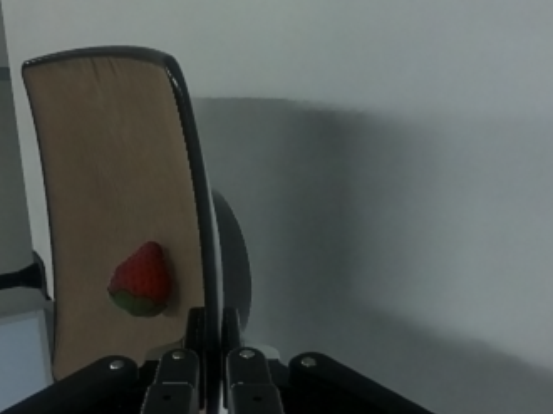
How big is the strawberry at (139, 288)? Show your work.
Actual size ≈ 3.2 cm
Endpoints: (117, 308), (167, 265)
Apparent size = √((167 − 117)² + (308 − 265)²) = 66 px
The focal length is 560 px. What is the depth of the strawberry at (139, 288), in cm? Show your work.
Depth = focal length × actual size / apparent size = 560 × 3.2 / 66 = 27.2 cm
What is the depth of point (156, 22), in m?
0.436
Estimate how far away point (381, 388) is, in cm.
15.3
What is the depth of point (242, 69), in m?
0.345
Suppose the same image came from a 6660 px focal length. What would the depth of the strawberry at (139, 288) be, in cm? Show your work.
Depth = focal length × actual size / apparent size = 6660 × 3.2 / 66 = 322.9 cm
